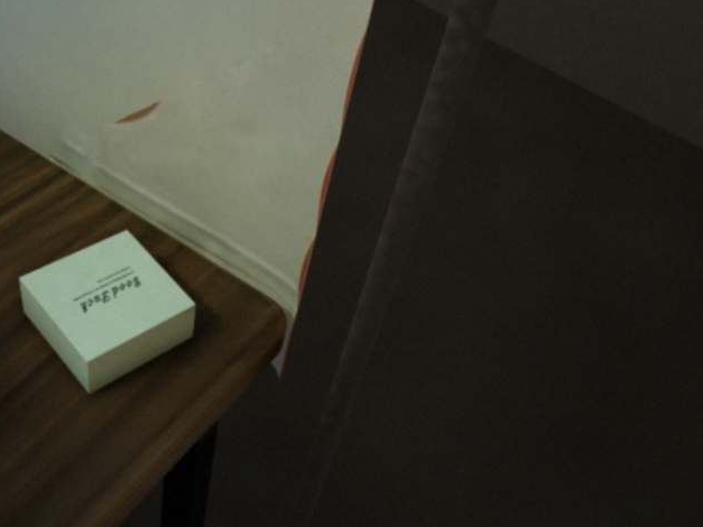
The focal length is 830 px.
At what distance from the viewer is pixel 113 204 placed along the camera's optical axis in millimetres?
623

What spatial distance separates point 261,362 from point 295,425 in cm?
84.2

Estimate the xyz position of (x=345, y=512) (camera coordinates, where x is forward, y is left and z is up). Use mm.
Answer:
(1294, 9, -389)

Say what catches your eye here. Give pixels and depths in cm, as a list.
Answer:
- white box (85,317): 50.9 cm

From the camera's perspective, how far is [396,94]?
2.06m

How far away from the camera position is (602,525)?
1366mm

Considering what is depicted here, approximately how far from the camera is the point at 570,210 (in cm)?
189.2

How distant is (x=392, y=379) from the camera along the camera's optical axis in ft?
4.86

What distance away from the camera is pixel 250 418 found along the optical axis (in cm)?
137.2

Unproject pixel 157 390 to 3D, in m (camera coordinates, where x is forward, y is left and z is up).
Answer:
(0.525, 0.122, -0.080)

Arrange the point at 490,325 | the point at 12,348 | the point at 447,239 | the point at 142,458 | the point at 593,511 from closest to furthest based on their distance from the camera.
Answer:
the point at 142,458, the point at 12,348, the point at 593,511, the point at 490,325, the point at 447,239

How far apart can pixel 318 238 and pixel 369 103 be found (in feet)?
1.59

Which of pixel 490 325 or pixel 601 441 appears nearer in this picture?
pixel 601 441

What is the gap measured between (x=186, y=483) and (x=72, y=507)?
0.22 m

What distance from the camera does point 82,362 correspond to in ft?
1.63

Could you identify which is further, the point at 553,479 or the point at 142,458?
the point at 553,479

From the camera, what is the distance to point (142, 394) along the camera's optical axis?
521mm

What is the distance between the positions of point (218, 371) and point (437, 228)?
126.1 cm
